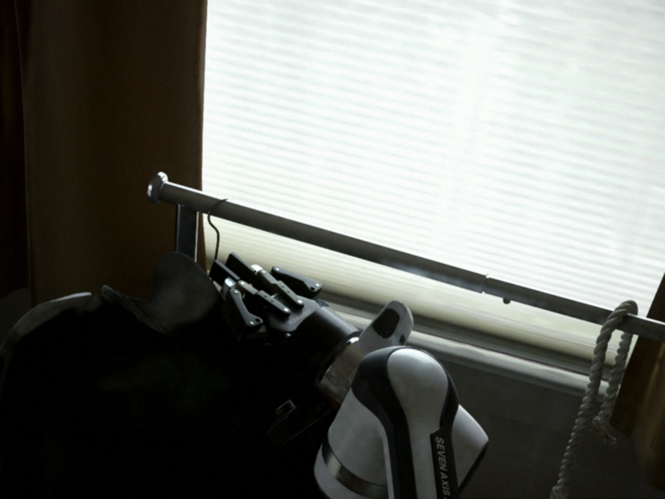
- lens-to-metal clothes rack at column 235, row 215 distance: 4.7 feet
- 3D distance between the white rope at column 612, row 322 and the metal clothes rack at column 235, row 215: 1.3 feet
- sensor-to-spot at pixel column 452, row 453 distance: 3.9 feet
